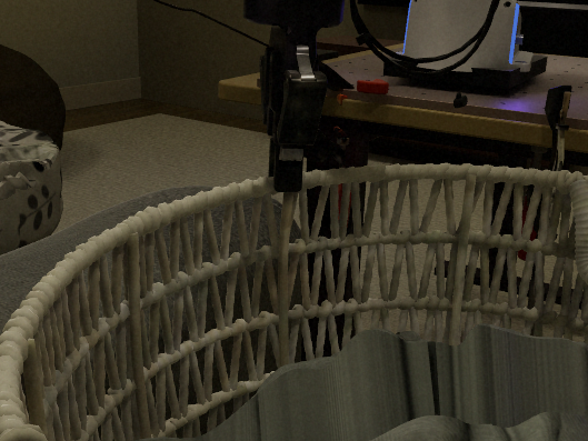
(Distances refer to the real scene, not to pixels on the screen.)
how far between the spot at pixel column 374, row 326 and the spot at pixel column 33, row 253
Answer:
about 33.0 cm
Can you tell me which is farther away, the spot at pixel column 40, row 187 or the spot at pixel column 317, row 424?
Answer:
the spot at pixel column 40, row 187
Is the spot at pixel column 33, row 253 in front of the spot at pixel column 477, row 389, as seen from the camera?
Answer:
nope
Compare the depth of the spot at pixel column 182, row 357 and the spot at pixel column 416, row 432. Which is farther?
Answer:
the spot at pixel column 182, row 357
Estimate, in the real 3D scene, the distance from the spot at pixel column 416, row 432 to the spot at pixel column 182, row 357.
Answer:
about 25.6 cm
